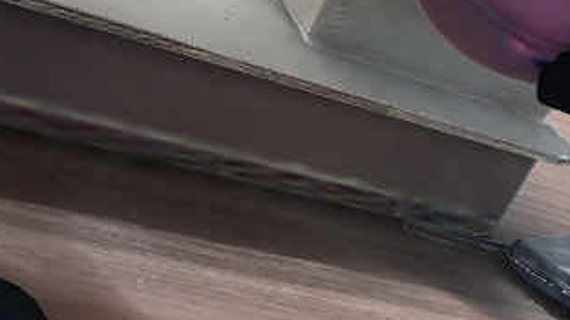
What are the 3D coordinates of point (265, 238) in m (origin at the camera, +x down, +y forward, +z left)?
(0.030, 0.359, 0.007)

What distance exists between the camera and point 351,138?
0.39 meters

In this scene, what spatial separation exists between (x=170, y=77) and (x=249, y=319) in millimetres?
97

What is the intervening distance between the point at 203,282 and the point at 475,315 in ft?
0.40

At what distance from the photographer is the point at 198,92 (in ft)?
1.17

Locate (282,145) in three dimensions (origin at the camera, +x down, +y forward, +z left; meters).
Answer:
(-0.006, 0.379, 0.001)

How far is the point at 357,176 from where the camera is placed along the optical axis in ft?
1.30

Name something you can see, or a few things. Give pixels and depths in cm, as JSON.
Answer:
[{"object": "dark thin strip", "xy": [497, 251], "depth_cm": 42.5}]

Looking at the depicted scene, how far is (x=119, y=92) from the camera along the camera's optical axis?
350mm

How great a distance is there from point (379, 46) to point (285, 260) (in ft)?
0.34

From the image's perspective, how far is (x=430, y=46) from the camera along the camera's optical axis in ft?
1.31

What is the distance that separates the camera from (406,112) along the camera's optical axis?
1.213ft

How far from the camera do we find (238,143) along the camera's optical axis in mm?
374

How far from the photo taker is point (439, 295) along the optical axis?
0.38 m
